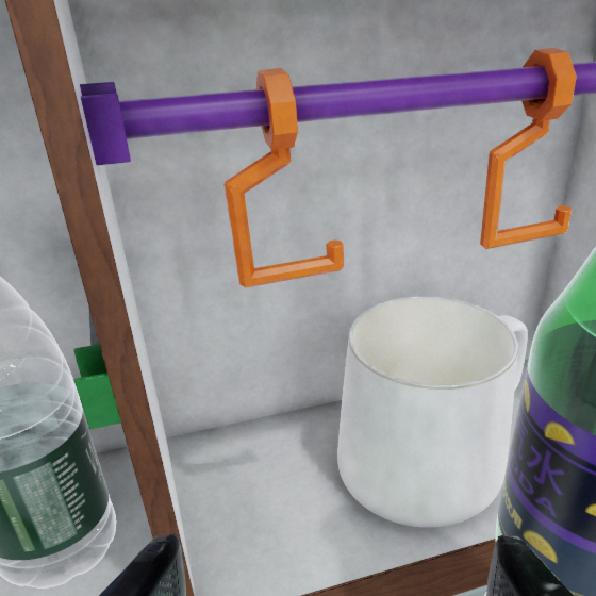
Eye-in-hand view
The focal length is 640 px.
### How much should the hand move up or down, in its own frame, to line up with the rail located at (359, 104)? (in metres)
The TCP, moving up or down in the tool frame to center on the rail located at (359, 104), needs to go 0.091 m up.

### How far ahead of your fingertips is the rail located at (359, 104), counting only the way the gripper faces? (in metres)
0.116 m more.

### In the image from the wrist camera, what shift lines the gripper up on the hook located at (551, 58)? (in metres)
I'd say 0.073 m to the right and 0.106 m up.

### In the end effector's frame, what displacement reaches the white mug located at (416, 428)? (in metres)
Using the gripper's own axes, the move from the fingertips to the white mug located at (416, 428) is 0.036 m to the right, 0.045 m down and 0.151 m forward.

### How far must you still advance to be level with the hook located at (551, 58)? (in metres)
0.135 m in the pointing direction.

